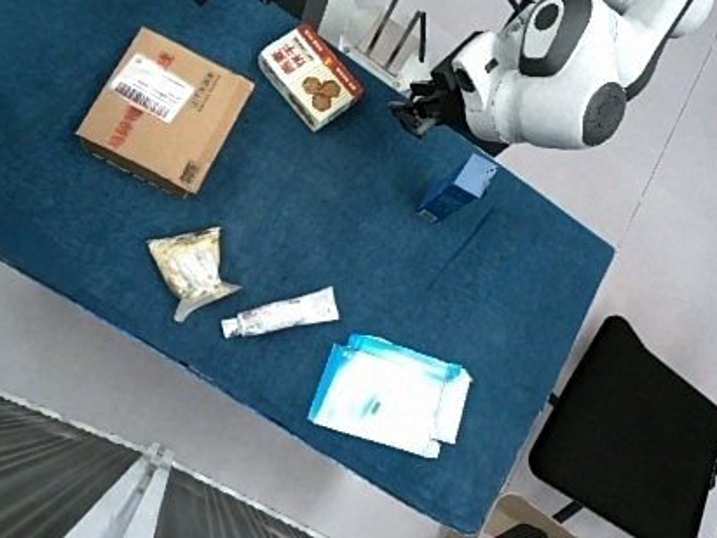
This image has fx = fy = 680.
Q: What's the length of the vector from the snack bag at (196, 252) to the white squeeze tube at (302, 306)? A rough figure will do.
A: 18 cm.
Q: Checking: how far is the cookie box at (292, 74) from my camera right now? A rough figure will do.
A: 113 cm.
Q: Between the brown cardboard box at (196, 105) and the spot at (573, 378), how far is it? A rough figure will do.
A: 99 cm.
